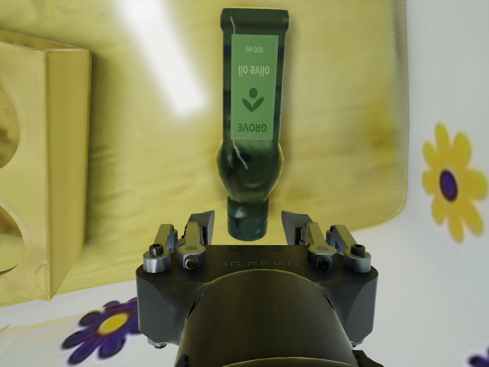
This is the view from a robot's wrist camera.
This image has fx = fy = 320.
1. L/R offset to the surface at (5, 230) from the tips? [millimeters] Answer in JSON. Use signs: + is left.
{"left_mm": 200}
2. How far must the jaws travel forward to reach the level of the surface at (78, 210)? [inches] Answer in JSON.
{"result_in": 0.3}
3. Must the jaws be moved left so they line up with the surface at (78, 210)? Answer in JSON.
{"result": true}
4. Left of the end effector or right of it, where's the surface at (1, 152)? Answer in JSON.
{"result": "left"}
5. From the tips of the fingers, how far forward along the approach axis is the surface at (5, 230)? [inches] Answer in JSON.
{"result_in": 0.9}
